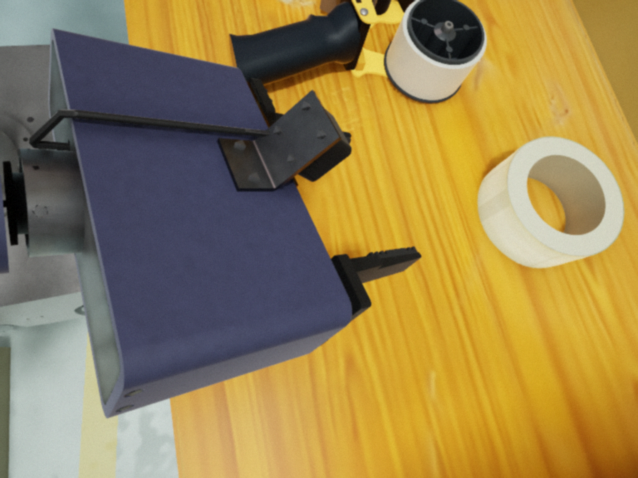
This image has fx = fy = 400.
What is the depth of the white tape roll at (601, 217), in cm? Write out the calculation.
Real size ≈ 12.4 cm
Opposite edges: (487, 235), (612, 173)
Size in the image = √((612 − 487)² + (235 − 173)²) = 140 px
Depth = focal length × real size / size in the image = 400 × 12.4 / 140 = 35.4 cm
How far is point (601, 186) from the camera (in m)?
0.359
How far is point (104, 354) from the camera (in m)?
0.124
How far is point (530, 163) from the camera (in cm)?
35.4
